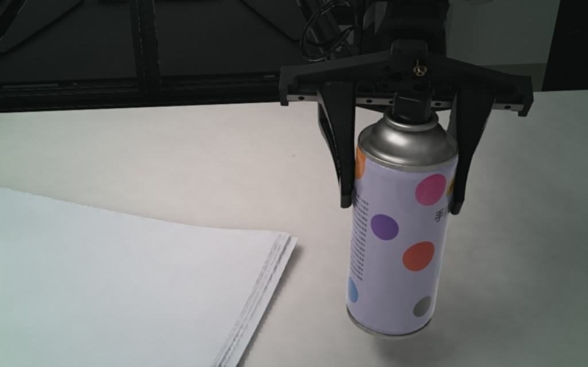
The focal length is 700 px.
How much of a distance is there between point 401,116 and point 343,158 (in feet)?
0.161

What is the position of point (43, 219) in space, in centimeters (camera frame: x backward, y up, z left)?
(-63.6, -3.3, 22.7)

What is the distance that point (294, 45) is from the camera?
3.620 feet

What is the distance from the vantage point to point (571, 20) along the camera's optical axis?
1.608m

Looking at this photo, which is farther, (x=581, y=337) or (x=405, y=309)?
(x=581, y=337)

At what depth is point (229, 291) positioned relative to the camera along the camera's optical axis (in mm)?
548

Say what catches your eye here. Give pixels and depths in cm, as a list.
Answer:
- spray can [401,196]: 40.0 cm

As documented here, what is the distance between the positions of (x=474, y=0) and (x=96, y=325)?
1.134 ft

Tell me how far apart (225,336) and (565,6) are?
1.416 m

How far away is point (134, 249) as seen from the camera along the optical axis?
60.0 centimetres

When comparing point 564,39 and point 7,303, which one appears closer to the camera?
point 7,303

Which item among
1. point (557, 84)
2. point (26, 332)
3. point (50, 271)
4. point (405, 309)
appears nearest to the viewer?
point (405, 309)

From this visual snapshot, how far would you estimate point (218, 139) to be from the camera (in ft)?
2.593

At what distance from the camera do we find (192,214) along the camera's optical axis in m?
0.658

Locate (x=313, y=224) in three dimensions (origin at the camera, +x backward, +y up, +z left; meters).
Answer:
(-0.646, -0.038, -0.018)

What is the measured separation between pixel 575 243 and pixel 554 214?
4.7 cm

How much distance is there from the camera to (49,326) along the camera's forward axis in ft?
1.692

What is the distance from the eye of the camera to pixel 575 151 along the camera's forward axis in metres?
0.777
